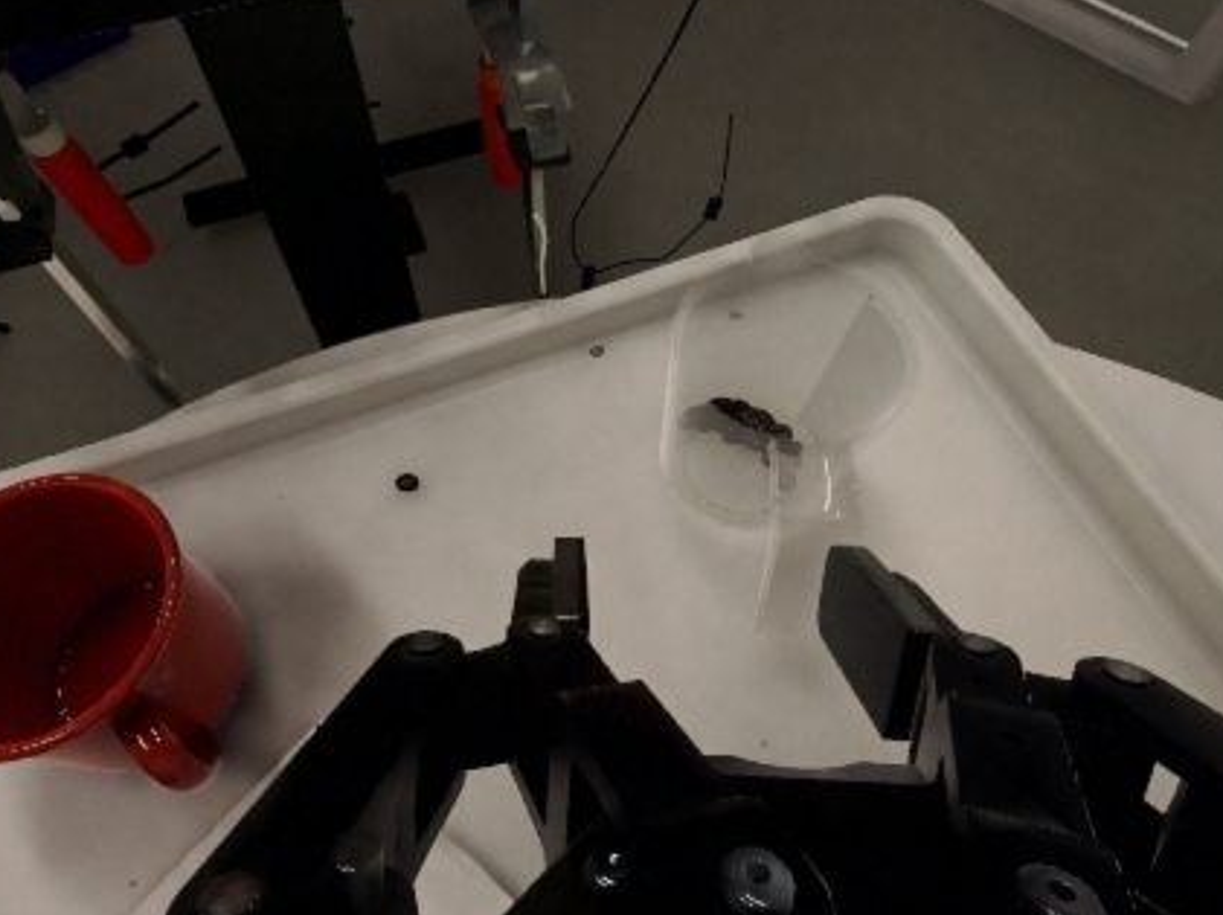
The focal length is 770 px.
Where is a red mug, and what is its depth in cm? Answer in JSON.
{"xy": [21, 594], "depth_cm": 28.3}
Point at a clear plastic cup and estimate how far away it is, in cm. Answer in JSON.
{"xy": [840, 341], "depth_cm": 29.6}
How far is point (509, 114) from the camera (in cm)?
30.1
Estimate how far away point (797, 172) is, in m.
1.433
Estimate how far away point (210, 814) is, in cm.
28.2
